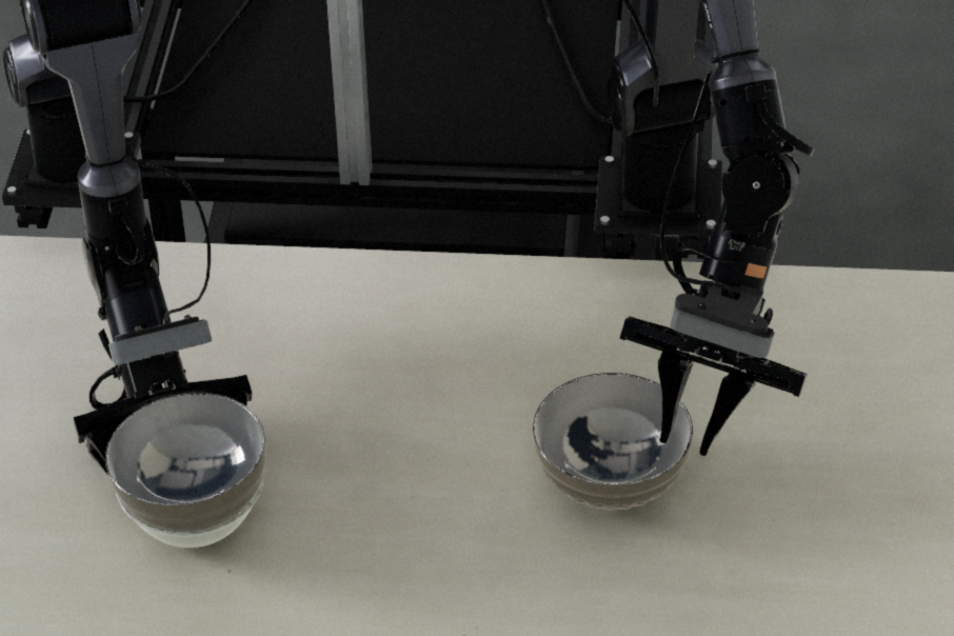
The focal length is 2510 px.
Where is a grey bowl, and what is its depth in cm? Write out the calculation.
Pixel: (211, 453)
Opposite edges: (105, 462), (265, 462)
Size in pixels = 265 - 105 = 160 px
Actual size ~ 14.3 cm
Distance from the camera = focal length * actual size / size in pixels = 2510 * 14.3 / 160 = 224.3 cm
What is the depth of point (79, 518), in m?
2.276
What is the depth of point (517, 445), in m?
2.315
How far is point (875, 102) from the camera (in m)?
3.848
